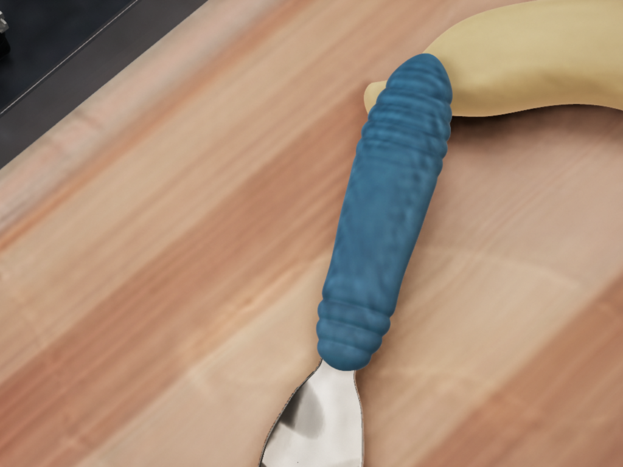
Input: What's the range from the camera to the spot at (454,466)?
Output: Around 36.6 cm.
Input: What is the depth value of the spot at (267,205)?
Output: Around 39.6 cm.
Input: Checking: how far is the fork at (415,146) from my camera right now?
Output: Around 36.7 cm.
Input: I'd like the distance from the camera to the spot at (27,436).
Output: Around 37.2 cm.
Input: depth of the spot at (51,155)
Output: Around 40.4 cm.
Input: Measure the straight-line distance from the fork at (415,146) to the spot at (454,466).
Output: Around 8.3 cm.
Input: Estimate, in the real 3D scene, the distance from the spot at (28,382) to the spot at (85,342).
Output: Around 1.8 cm.
Input: Can you tell how far the spot at (85,342) is from the camera?
Output: Around 38.2 cm.
